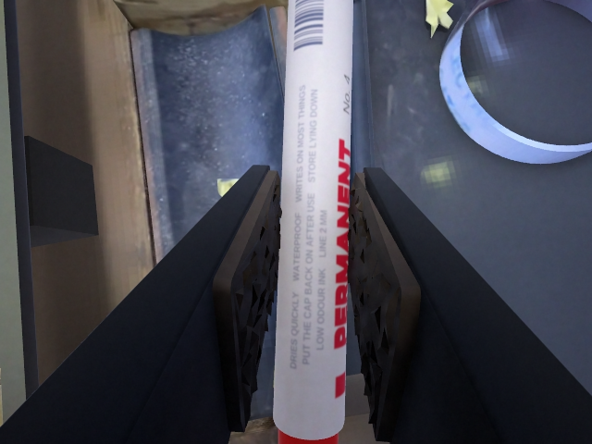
**Question:** distance camera the yellow scrap at [432, 13]
(Unit: millimetres) Answer in JSON.
**Answer:** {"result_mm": 180}

**Question:** What's the z-distance of the white marker at [315, 403] from the camera (millimetres)? Answer in JSON.
**Answer:** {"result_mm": 69}

**Question:** the depth at point [368, 93] (millimetres)? Answer in JSON.
**Answer:** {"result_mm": 167}

**Question:** In this picture, how far from the camera is the white tape ring at [533, 152] (millimetres)? Answer in JSON.
**Answer:** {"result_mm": 158}

**Question:** Estimate the distance from the camera to point [574, 2]. (Unit: millimetres) Answer in JSON.
**Answer:** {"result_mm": 178}

**Question:** Which is nearer to us in this shot, point [1, 6] or point [194, 209]? Answer in JSON.
**Answer:** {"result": "point [1, 6]"}

